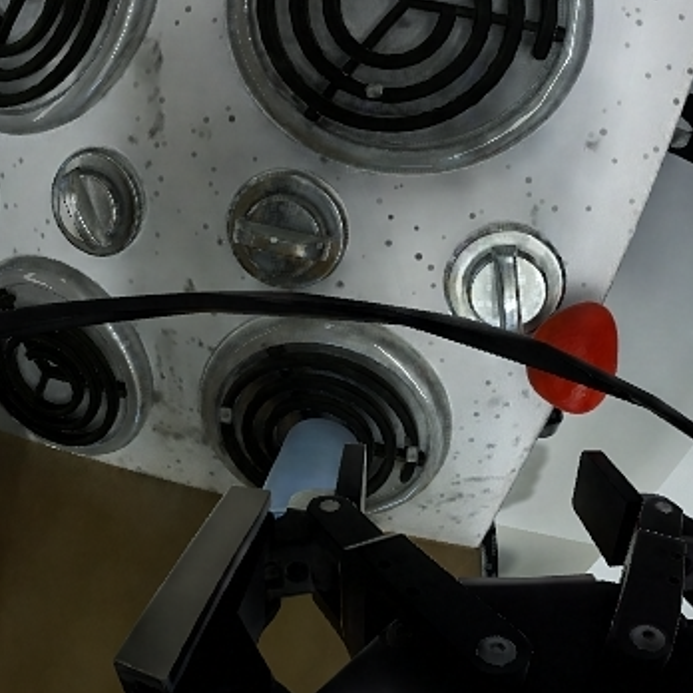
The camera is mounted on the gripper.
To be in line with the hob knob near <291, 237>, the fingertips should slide 65 mm to the left.
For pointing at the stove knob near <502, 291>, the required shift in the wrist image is up.
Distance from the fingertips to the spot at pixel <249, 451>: 139 mm.
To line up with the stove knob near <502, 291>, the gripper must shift right.
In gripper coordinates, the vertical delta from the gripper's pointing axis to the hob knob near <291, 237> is 71 mm up.
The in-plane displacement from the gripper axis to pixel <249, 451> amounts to 100 mm to the left and 38 mm down.
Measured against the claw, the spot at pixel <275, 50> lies left.
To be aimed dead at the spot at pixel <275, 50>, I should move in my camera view up.
